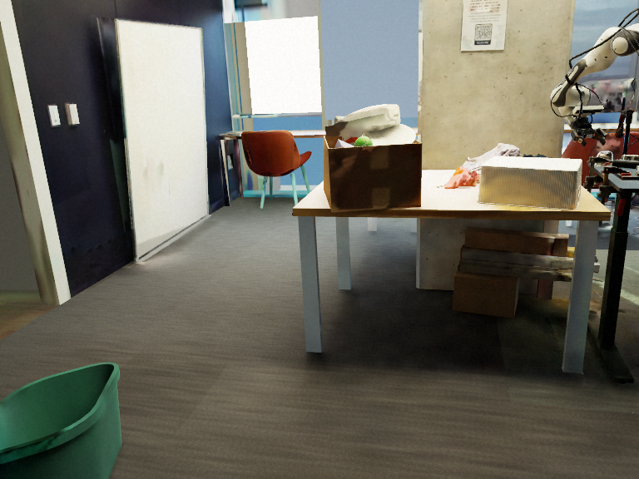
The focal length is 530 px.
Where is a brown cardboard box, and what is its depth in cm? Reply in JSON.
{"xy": [385, 185], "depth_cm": 216.2}
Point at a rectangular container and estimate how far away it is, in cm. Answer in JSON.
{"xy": [517, 188], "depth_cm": 212.4}
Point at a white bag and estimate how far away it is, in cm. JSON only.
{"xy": [354, 128], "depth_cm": 232.3}
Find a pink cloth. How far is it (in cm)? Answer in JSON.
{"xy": [465, 177], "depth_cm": 250.8}
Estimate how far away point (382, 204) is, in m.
2.187
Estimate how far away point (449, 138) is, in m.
2.936
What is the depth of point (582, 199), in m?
2.193
